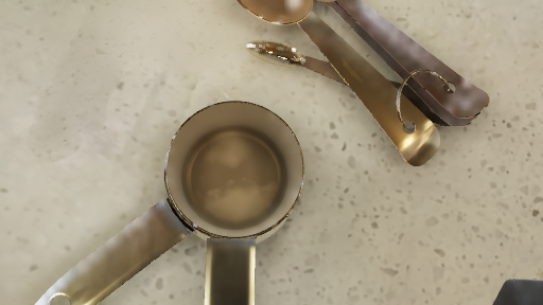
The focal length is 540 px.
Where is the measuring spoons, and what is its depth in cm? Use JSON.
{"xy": [395, 95], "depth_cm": 25.0}
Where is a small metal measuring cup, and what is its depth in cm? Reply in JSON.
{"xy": [219, 159], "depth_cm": 24.0}
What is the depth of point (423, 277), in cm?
23.9
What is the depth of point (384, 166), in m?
0.252
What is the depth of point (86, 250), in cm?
23.3
